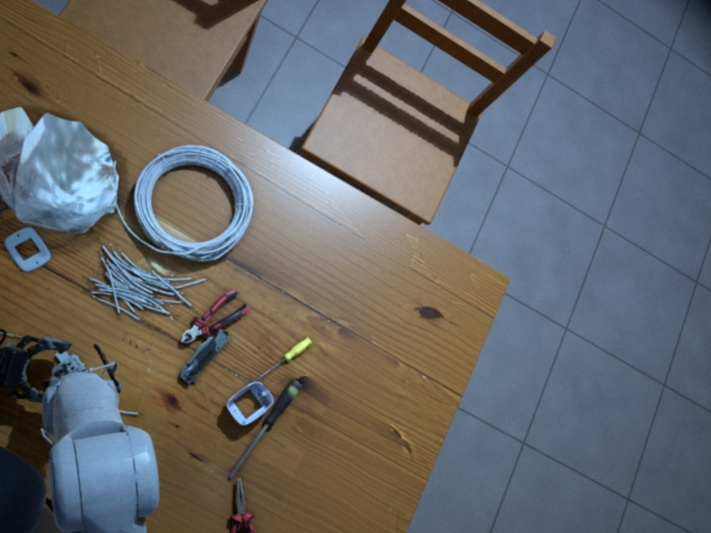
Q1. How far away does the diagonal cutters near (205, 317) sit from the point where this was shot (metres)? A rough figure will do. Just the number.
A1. 1.5

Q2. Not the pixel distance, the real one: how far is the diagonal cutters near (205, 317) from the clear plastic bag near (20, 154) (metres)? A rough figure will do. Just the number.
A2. 0.5

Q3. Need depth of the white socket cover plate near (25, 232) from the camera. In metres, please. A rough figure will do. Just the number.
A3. 1.5

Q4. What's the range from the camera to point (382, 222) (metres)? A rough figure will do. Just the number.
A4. 1.7

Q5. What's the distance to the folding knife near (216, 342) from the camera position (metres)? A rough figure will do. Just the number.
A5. 1.6

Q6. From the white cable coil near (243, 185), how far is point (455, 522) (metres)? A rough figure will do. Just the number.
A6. 1.4

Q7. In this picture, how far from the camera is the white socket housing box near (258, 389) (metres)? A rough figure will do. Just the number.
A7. 1.6

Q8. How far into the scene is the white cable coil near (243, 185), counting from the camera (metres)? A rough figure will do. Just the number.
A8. 1.6

